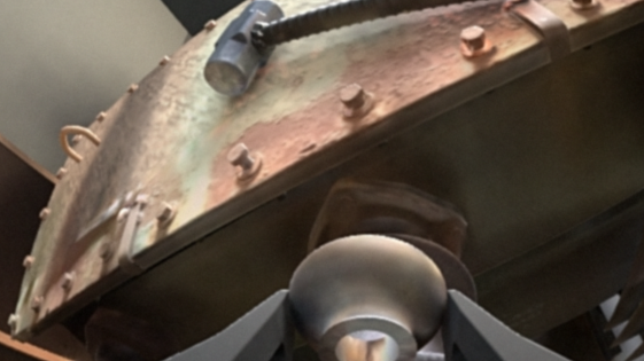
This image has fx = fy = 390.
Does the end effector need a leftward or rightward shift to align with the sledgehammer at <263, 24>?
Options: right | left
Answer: left
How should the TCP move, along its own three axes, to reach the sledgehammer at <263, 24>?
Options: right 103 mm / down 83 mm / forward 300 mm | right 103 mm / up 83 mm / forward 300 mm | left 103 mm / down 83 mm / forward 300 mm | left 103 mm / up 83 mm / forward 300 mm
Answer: left 103 mm / up 83 mm / forward 300 mm
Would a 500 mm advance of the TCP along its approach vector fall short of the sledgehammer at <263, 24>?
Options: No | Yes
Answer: No
